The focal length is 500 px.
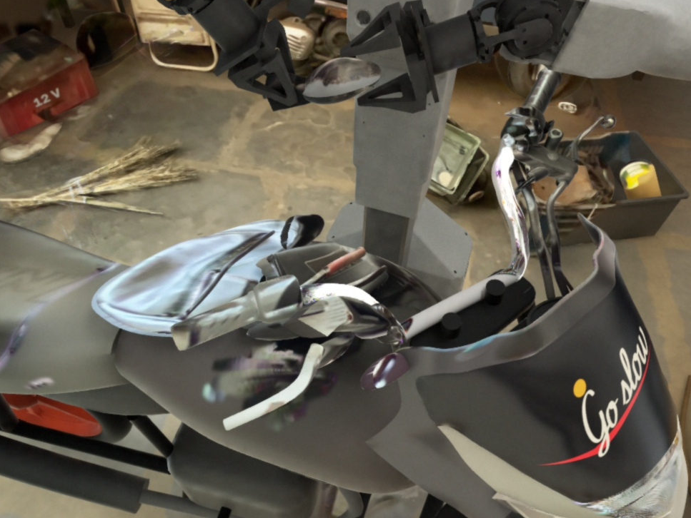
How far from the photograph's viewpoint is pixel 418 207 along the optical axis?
1213 millimetres

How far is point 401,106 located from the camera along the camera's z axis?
63.5 cm

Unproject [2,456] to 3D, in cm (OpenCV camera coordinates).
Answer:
(-83.1, 47.9, 119.8)

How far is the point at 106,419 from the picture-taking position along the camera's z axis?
1275 mm

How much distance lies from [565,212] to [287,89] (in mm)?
1668

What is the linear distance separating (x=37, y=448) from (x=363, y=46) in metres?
1.262

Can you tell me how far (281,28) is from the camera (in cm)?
60.5

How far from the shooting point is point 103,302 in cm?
75.9

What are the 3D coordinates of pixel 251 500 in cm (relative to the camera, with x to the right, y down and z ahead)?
(-20.6, 52.8, 108.4)

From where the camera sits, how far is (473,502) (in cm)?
58.5

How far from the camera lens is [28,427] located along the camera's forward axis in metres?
1.266

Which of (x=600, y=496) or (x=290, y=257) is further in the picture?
(x=290, y=257)

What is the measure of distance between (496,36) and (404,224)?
2.457 feet

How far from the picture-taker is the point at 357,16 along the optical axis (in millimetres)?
894

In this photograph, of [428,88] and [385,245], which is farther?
[385,245]

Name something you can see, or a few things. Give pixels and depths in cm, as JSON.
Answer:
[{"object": "handlebar", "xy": [366, 321], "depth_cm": 54.7}, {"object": "straw broom", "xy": [136, 179], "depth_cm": 233.6}, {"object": "glossy motorcycle accessory", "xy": [324, 80], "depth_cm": 60.7}]

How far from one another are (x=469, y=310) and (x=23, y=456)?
116.5 cm

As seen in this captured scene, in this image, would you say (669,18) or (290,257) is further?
(290,257)
